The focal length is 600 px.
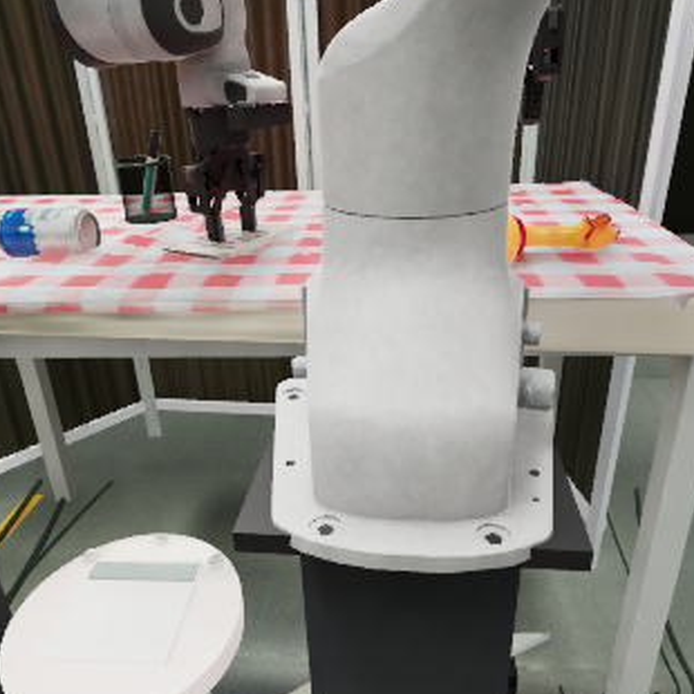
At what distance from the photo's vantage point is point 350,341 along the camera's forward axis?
30.7 cm

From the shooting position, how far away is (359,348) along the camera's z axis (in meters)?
0.303

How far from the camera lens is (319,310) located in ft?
1.110

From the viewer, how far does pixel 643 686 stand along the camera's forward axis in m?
0.847

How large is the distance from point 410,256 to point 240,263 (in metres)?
0.453

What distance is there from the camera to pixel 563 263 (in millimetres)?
693

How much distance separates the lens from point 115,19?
604 mm

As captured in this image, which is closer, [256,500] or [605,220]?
[256,500]

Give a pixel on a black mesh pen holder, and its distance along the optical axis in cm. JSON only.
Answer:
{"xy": [148, 191], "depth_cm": 93.2}

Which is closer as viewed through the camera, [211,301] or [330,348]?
[330,348]

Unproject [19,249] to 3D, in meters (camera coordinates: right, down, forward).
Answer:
(-0.414, -0.126, 0.764)

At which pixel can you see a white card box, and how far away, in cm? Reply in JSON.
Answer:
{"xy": [195, 249], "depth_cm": 76.4}

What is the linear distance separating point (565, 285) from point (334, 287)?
1.238ft

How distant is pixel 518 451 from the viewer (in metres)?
0.346

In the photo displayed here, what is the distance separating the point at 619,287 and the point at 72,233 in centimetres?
63.7

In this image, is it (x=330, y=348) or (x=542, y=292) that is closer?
(x=330, y=348)

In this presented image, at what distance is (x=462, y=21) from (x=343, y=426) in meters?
0.193

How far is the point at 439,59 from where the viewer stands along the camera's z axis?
10.89 inches

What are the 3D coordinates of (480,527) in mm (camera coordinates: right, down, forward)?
(64, 86, 293)

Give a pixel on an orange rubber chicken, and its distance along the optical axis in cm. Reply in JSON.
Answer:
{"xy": [583, 231], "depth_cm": 71.7}
